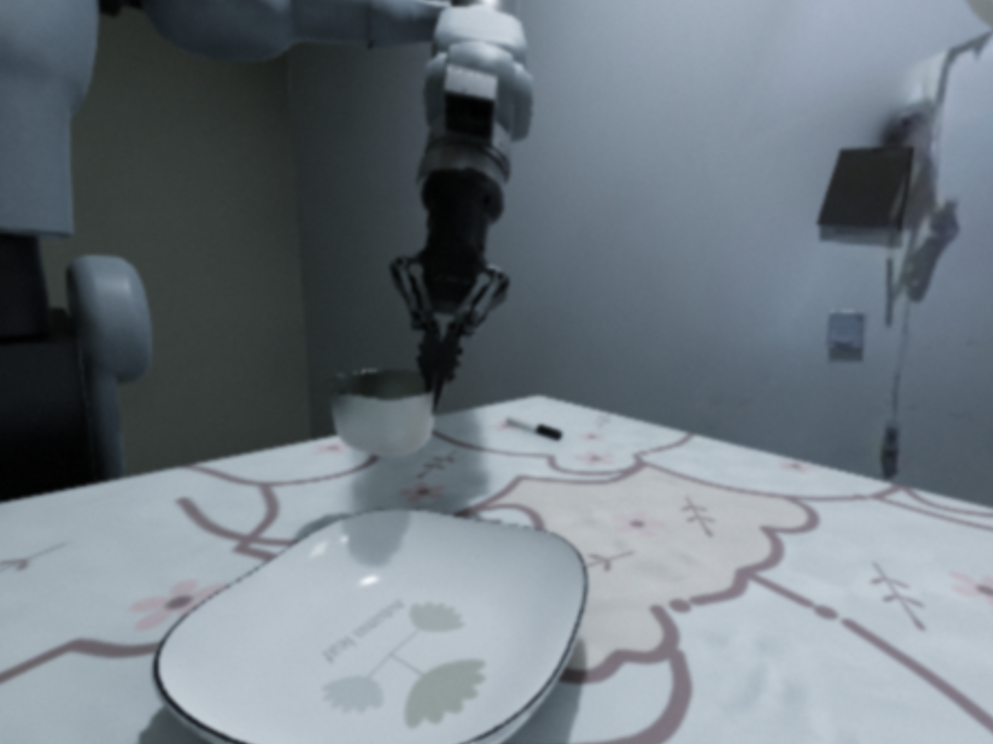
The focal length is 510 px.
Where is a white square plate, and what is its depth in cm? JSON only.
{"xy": [428, 632], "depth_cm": 28.6}
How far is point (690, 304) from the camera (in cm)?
98.3
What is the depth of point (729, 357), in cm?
94.0
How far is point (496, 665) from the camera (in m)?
0.26
